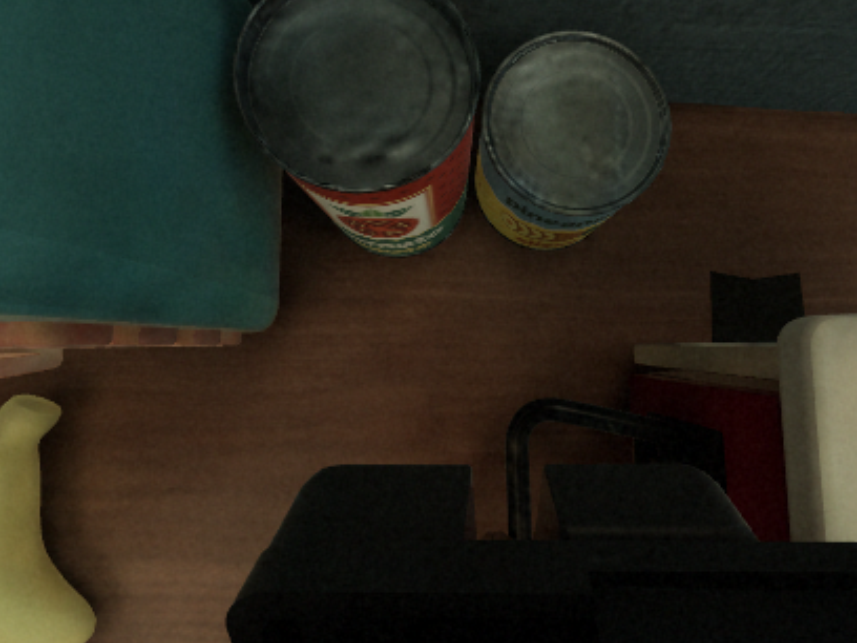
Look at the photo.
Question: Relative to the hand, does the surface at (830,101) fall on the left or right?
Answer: Right

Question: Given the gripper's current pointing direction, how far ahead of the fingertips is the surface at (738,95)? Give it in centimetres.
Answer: 11.2 cm

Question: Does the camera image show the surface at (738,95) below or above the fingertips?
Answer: Above

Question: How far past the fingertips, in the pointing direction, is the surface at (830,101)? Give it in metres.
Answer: 0.116 m

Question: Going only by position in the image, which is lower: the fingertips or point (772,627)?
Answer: Point (772,627)

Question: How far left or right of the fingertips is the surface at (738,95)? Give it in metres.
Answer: Right: 0.115 m

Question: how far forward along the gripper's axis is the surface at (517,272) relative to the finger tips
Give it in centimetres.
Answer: 7.3 cm

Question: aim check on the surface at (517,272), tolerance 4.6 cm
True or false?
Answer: False

